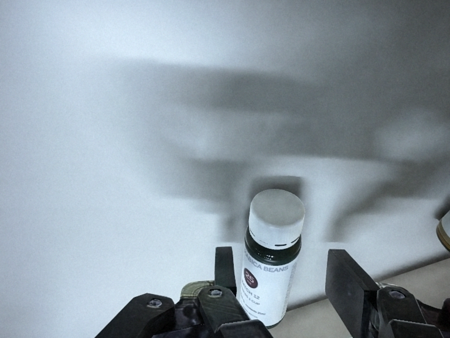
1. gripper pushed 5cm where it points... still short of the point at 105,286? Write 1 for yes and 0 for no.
0
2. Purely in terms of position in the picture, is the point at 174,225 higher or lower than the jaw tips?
Higher.
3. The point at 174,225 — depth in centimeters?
16.8cm.
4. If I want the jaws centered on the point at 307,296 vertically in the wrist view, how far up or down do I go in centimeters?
Down 3.8cm.
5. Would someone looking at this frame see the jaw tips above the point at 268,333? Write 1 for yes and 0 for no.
1.
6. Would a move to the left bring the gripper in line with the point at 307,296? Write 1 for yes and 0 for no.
0
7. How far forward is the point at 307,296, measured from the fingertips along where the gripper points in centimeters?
4.0cm.
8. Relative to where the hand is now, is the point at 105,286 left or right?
Left.
